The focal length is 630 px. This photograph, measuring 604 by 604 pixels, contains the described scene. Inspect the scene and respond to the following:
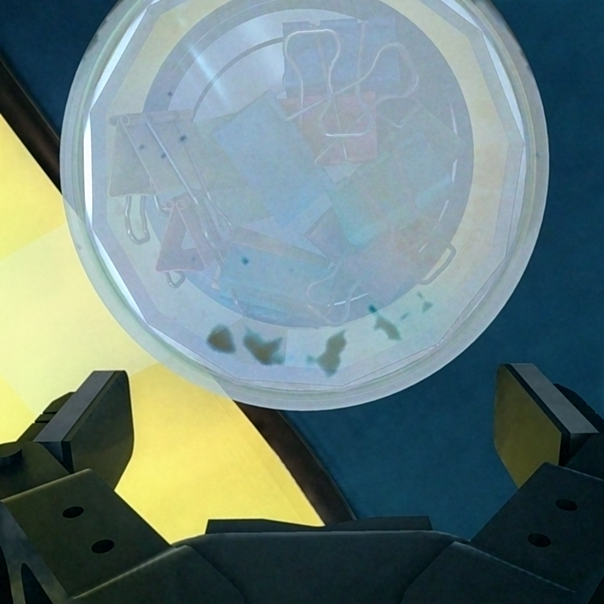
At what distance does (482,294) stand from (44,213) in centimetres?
13.7

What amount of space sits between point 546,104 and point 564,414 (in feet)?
0.37

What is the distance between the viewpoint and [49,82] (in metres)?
0.19

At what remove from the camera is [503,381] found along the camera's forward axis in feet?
0.47

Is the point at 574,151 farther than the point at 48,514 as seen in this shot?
Yes

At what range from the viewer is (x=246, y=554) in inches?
3.16

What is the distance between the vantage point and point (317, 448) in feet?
0.73

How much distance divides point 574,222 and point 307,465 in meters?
0.12

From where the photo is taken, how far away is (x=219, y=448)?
0.22 meters

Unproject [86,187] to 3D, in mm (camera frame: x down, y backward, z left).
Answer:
(-24, -134, 46)

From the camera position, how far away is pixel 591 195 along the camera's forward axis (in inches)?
7.82

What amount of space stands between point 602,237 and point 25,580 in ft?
0.61

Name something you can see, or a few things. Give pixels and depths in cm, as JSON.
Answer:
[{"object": "round clear container", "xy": [457, 9], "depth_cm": 12.4}]

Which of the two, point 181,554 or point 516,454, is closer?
point 181,554

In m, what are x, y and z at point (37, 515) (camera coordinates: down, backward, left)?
(0.027, -0.079, 0.033)

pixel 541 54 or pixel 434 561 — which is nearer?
pixel 434 561

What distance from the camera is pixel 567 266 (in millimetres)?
205

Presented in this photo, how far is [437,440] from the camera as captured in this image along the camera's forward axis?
0.22 meters
